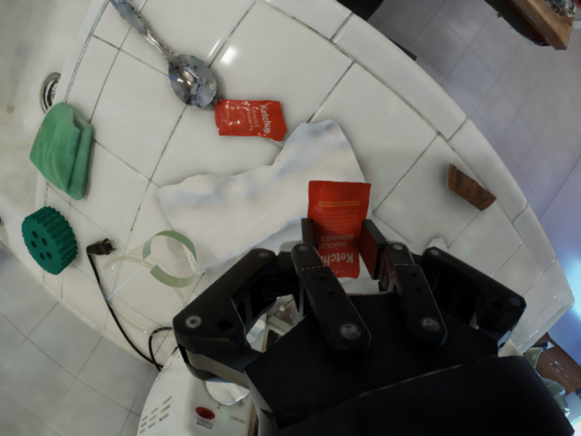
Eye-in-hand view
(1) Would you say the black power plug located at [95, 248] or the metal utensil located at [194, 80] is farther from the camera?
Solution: the black power plug
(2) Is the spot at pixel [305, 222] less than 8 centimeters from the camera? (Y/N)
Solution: N
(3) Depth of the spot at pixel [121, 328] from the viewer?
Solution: 38.9 centimeters
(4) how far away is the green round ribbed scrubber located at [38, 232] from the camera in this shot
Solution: 27.1 centimeters
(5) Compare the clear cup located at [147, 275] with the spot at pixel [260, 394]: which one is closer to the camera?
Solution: the spot at pixel [260, 394]
